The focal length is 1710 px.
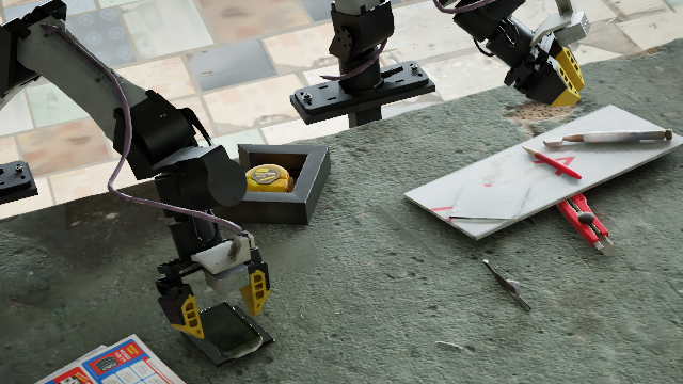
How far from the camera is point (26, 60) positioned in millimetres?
2114

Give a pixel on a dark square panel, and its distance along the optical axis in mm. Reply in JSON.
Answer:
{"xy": [209, 355], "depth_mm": 2076}

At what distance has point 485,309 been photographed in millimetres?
2114

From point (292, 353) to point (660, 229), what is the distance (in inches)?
20.37

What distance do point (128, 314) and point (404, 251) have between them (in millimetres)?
368

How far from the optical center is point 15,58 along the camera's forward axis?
6.970ft

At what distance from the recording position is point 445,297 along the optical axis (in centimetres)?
214.4

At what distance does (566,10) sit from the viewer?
230.7 cm

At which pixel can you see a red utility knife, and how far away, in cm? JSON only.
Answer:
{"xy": [596, 238], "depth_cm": 219.7}

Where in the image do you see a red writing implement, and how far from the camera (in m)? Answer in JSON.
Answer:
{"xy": [541, 158], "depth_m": 2.366}

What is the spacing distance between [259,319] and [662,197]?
0.571 metres

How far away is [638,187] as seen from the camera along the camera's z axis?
7.590 feet

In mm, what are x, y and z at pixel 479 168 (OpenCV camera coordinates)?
(193, -34, 2381)

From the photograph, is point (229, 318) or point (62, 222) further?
point (62, 222)

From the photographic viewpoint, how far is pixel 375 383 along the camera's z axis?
201.3cm

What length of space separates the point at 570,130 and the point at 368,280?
1.424ft

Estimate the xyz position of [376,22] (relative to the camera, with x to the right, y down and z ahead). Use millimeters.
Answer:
(51, -249, 2513)

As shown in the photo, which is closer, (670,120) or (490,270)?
(490,270)

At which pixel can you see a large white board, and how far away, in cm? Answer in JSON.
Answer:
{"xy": [603, 169], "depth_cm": 232.7}

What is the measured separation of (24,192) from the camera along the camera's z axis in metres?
2.461

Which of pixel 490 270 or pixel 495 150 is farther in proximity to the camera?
pixel 495 150

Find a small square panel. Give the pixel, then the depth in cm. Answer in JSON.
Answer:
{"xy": [501, 201], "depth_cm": 228.3}
